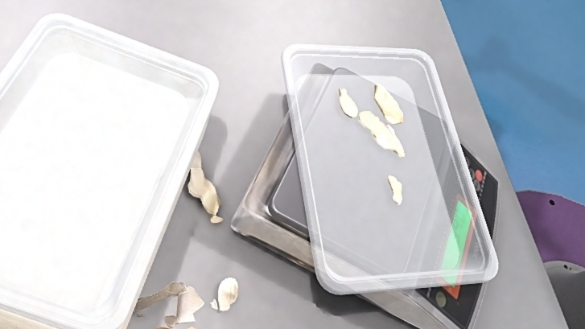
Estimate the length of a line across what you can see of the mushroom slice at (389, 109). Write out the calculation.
Physical size ≈ 4.7 cm
Edges: (375, 84), (398, 123)
Size in the image = sqrt((398 - 375)^2 + (123 - 84)^2) = 45 px
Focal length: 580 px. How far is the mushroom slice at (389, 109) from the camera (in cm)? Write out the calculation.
Depth = focal length * physical size / size in the image = 580 * 4.7 / 45 = 60.6 cm
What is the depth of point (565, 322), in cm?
60.9
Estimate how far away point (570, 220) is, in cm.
122.3
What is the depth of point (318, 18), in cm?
75.0
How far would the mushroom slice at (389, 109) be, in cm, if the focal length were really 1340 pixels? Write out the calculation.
Depth = focal length * physical size / size in the image = 1340 * 4.7 / 45 = 140.0 cm
